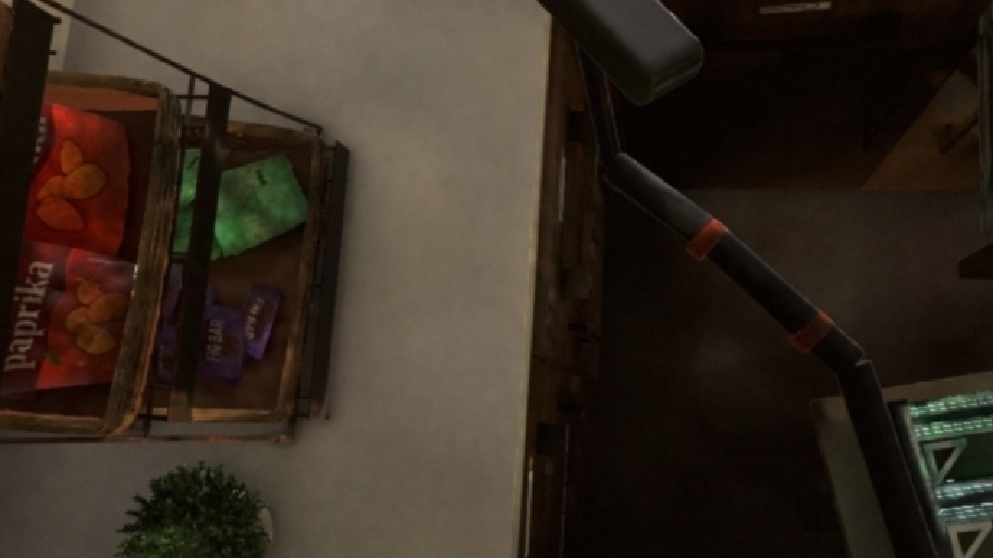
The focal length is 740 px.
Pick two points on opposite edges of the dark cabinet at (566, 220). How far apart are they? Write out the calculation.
True size ≈ 35.4 cm
Endpoints: (558, 363), (576, 72)
Size in the image = √((576 - 558)² + (363 - 72)²) = 292 px
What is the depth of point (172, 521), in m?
0.65
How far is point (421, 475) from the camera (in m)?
0.72
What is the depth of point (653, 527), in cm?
147.9
